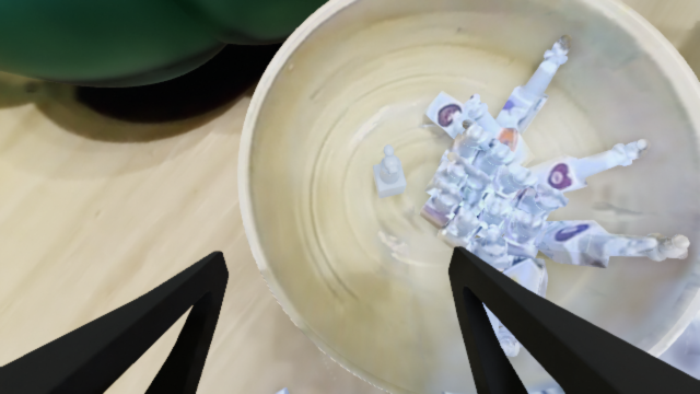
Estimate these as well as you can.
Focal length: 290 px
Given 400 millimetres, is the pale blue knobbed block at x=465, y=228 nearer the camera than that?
yes
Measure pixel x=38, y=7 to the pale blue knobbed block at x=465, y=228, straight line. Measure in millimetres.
In the real scene, pixel x=38, y=7 and the pale blue knobbed block at x=465, y=228 are separated by 276 millimetres, point to point.
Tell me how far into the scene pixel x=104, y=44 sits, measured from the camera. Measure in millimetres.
The photo places pixel x=104, y=44 at a depth of 185 millimetres.
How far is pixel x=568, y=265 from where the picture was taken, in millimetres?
Pixel x=568, y=265 has a depth from the camera of 217 millimetres.
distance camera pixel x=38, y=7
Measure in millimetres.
In this image, the depth of pixel x=38, y=7 is roughly 152 millimetres.
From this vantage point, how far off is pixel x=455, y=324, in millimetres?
As far as I can tell, pixel x=455, y=324 is 217 millimetres from the camera.
